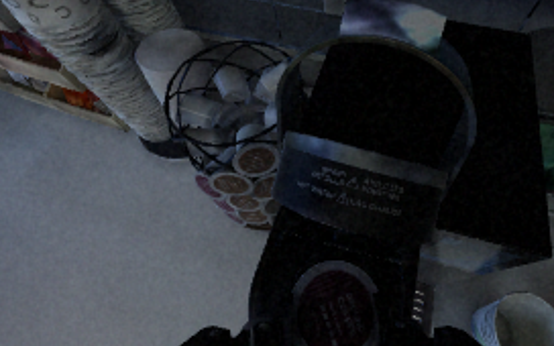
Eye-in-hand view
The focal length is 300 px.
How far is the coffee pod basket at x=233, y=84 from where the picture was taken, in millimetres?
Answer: 424 millimetres
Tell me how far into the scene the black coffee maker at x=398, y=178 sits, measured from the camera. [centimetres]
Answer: 14.2 centimetres
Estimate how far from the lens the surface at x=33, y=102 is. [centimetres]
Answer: 78.2 centimetres
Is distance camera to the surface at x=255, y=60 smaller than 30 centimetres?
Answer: No
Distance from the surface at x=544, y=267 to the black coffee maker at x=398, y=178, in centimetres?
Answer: 51.7 centimetres
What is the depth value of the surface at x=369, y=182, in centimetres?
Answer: 14.4 centimetres
